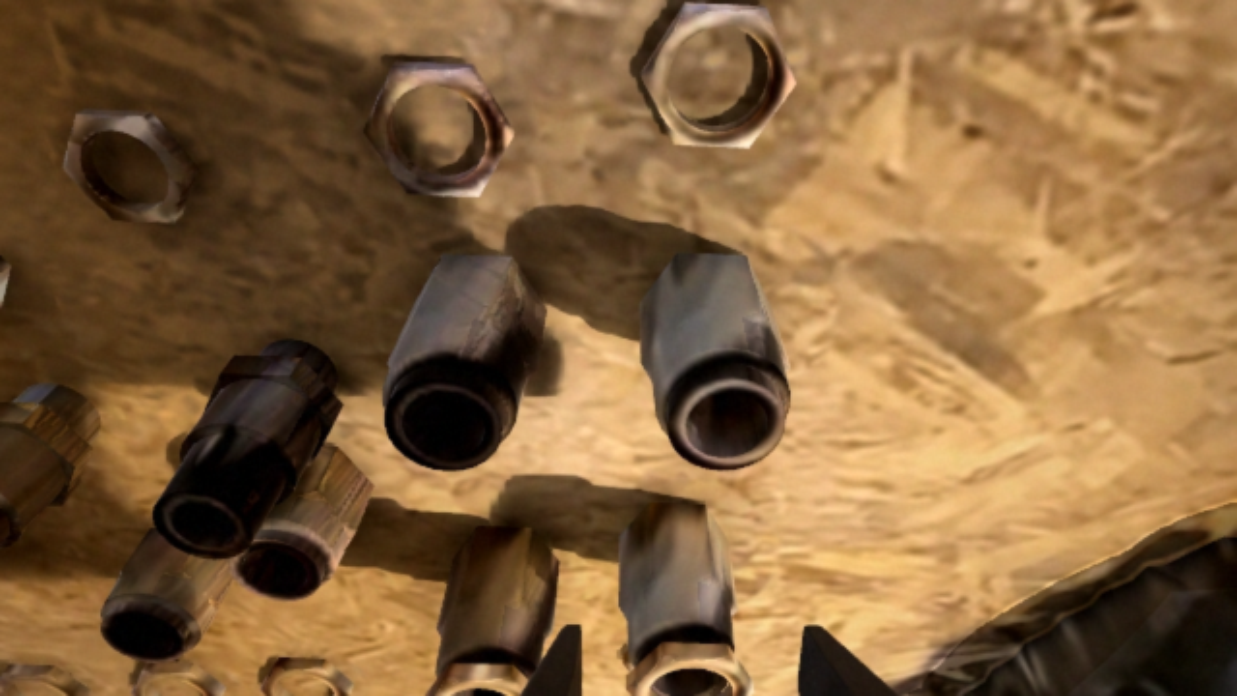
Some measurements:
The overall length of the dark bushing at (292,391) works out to five centimetres.
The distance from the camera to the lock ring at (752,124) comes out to fifteen centimetres.
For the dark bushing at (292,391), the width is two centimetres.
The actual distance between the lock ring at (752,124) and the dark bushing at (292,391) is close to eleven centimetres.
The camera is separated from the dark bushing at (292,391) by seventeen centimetres.
